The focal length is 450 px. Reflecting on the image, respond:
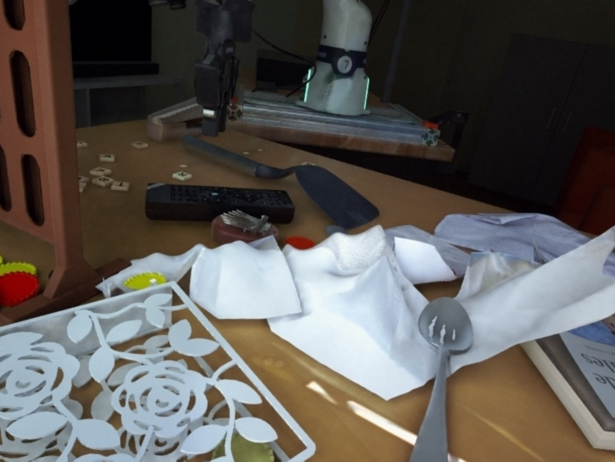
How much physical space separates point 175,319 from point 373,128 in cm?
83.1

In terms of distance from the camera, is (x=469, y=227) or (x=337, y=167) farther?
(x=337, y=167)

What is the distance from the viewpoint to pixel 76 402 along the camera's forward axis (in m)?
0.252

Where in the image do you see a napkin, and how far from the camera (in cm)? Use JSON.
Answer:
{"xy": [390, 348], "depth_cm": 32.1}

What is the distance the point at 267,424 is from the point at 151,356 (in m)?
0.076

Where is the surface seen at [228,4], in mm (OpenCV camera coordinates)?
(-95, -273, 546)

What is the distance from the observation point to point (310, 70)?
106.1cm

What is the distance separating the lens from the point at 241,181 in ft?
2.060

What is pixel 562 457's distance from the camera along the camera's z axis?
276mm

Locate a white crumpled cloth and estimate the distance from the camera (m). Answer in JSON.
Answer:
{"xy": [523, 307], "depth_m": 0.341}

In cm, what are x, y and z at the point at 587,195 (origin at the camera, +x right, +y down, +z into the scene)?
(105.4, -13.4, 171.6)

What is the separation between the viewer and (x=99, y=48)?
2160 mm

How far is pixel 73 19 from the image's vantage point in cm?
200.2

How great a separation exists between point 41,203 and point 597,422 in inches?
15.72

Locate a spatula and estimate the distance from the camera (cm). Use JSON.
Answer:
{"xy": [362, 211], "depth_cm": 57.5}

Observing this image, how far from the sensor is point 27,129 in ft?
0.998

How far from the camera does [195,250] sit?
15.38 inches

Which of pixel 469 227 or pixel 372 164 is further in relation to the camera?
pixel 372 164

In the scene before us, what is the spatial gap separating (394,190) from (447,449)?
1.560 ft

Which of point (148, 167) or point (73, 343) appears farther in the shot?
point (148, 167)
